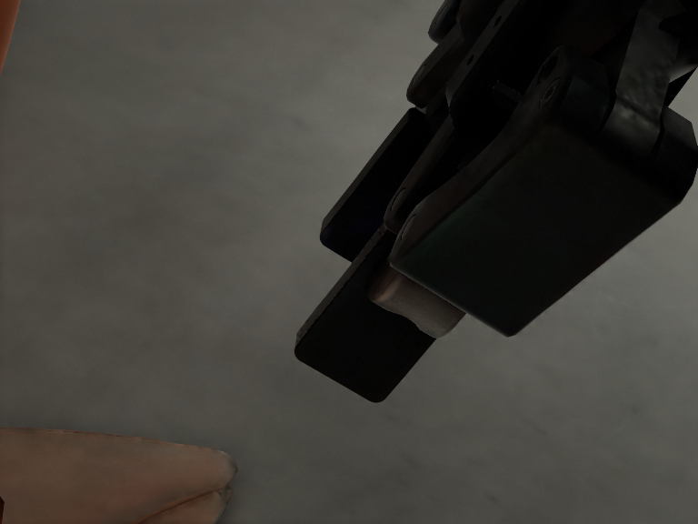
Prompt: How far back from the lens is point <505, 287>? Round it. Tell me briefly.
Response: 36 centimeters, roughly.

Prompt: Point <561, 222> is how far from the camera? Round it. Answer in a sentence.
Response: I'd estimate 34 centimeters.

Prompt: dist point <405, 120> to point <505, 287>? Round it. Tell me briefly.
Response: Roughly 8 centimeters.

Prompt: Relative to the camera, is point <405, 120> nearer than point <103, 345>?
Response: yes

Prompt: Tell me whether point <262, 148> is closer to the camera than point <109, 473>.
Response: no

